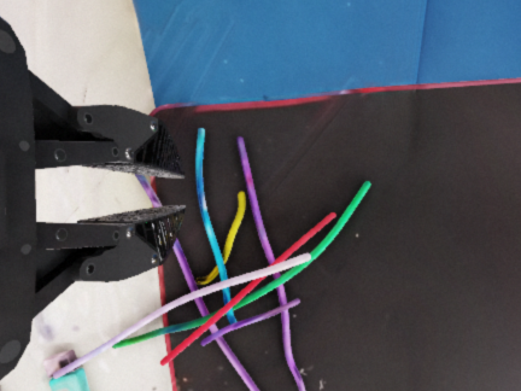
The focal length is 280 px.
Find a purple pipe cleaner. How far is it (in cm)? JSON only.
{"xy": [251, 187], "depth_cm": 25.3}
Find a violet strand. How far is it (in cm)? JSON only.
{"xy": [293, 303], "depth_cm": 25.3}
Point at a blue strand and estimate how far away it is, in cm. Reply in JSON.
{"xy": [208, 225], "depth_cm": 24.9}
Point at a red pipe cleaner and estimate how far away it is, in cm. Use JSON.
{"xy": [223, 310], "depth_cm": 23.9}
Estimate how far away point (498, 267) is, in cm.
28.0
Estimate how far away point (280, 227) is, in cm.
26.6
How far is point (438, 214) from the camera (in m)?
0.274
